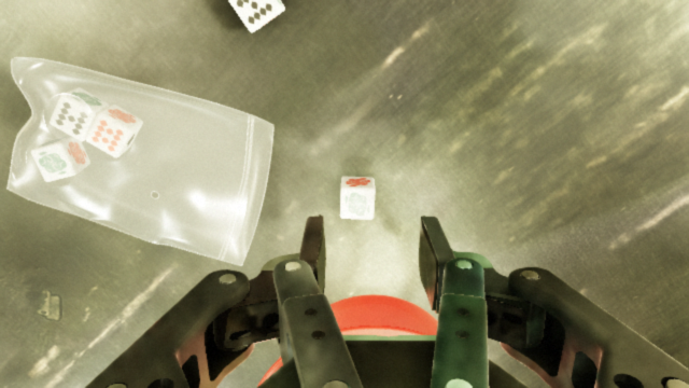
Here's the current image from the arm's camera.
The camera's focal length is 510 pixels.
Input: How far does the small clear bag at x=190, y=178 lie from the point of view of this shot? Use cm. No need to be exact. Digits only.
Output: 23
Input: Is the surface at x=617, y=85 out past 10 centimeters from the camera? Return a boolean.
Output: true
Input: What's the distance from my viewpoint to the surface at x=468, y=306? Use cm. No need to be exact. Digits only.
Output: 13
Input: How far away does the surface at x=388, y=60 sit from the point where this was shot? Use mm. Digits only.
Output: 229
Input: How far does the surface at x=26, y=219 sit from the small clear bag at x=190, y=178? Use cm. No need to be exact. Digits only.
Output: 10
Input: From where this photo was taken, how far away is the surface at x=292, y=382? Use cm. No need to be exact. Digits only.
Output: 11
